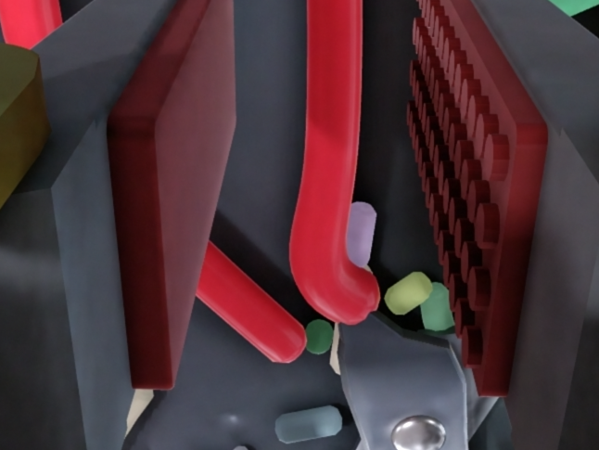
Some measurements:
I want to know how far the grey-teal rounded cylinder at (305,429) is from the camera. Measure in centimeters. 18.3 centimetres
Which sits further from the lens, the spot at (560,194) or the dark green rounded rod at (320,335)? the dark green rounded rod at (320,335)
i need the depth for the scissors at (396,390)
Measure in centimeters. 17.2 centimetres
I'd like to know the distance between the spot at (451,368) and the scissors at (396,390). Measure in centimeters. 1.1 centimetres
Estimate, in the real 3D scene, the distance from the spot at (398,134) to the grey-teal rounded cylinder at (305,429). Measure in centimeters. 6.5 centimetres
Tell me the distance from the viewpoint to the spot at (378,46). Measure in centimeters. 15.2 centimetres
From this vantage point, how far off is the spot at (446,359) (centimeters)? 16.9 centimetres
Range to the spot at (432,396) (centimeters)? 17.3 centimetres
